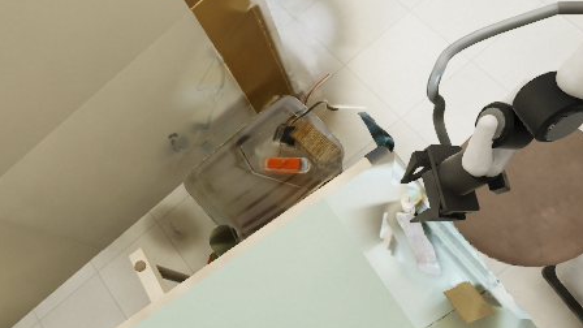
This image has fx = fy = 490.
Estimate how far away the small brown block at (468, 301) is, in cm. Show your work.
Physical size ≈ 5.9 cm
Edge pixels: (456, 286), (481, 317)
Size in the image = sqrt((481 - 456)^2 + (317 - 286)^2) = 40 px
Depth = focal length * physical size / size in the image = 490 * 5.9 / 40 = 72.3 cm
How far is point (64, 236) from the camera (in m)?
1.689
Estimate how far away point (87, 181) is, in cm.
154.2
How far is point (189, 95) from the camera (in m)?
1.521
